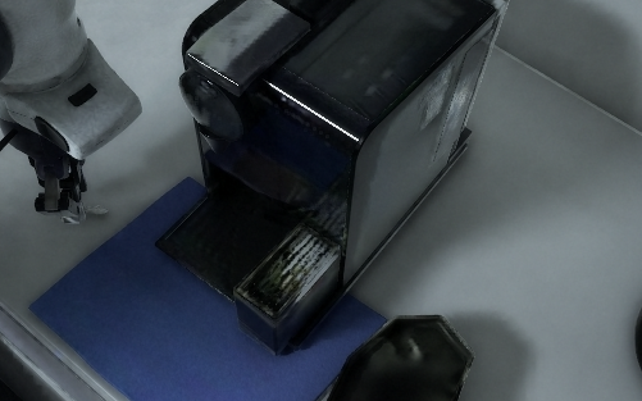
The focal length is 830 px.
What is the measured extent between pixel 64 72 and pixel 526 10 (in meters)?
0.52

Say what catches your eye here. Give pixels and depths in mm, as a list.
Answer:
- black coffee machine (321,124): 590 mm
- blue mat (236,392): 718 mm

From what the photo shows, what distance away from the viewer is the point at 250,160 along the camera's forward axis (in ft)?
2.29

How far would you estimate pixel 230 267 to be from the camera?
781 mm

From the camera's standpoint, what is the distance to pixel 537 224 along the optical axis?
835mm

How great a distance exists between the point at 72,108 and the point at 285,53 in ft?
0.52

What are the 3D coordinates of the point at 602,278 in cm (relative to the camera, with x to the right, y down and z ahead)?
(27.6, 7.6, 80.5)

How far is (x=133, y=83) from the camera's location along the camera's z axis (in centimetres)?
90.4

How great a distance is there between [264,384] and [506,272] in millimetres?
260

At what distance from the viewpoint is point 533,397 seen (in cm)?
73.6

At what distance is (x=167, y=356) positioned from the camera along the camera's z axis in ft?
2.40

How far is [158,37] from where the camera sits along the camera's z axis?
37.08 inches

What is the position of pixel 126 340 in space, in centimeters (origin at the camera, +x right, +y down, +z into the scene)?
(-17.3, 12.4, 73.9)

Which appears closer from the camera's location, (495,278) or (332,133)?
(332,133)

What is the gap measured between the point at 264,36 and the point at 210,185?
0.23m

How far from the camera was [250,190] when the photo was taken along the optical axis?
829 millimetres

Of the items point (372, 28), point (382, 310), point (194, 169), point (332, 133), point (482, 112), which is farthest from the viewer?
point (482, 112)
